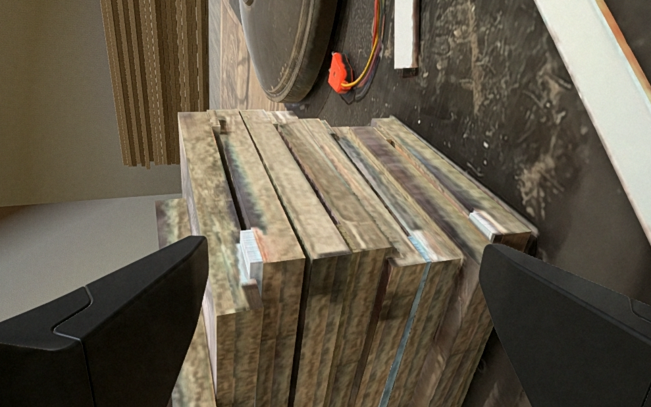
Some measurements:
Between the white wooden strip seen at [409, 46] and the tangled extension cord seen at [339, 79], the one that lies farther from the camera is the tangled extension cord.
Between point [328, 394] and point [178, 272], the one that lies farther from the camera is point [328, 394].
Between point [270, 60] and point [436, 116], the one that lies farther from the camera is point [270, 60].
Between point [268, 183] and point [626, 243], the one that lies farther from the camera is point [268, 183].
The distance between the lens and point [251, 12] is 25 inches.
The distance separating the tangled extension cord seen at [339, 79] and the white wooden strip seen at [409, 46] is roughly 5 inches.
